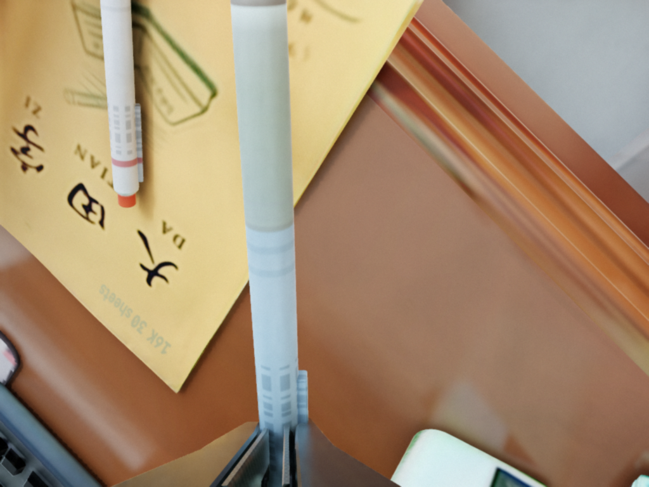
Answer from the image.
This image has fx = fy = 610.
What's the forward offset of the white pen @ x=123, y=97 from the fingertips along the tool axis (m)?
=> 0.118 m
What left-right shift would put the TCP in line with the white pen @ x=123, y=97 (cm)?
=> left: 7.1 cm
